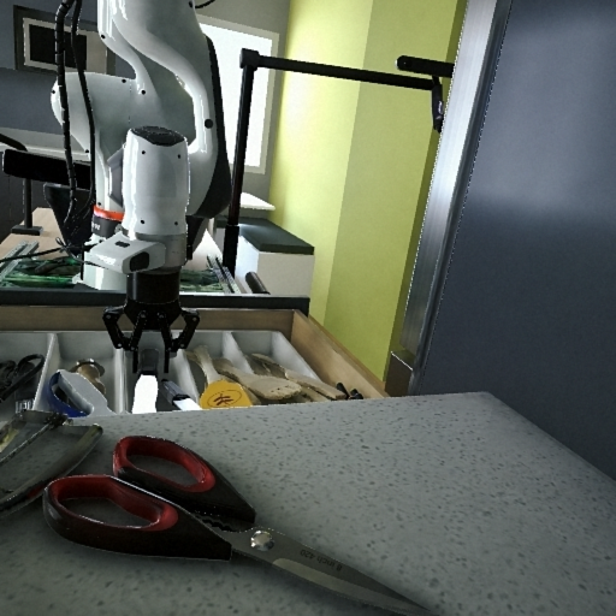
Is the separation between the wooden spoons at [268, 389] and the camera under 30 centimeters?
no
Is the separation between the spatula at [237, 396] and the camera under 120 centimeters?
yes
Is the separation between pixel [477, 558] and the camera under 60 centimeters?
yes
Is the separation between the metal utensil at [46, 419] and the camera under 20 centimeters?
no
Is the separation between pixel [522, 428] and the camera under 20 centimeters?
no
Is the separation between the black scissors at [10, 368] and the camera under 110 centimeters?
yes
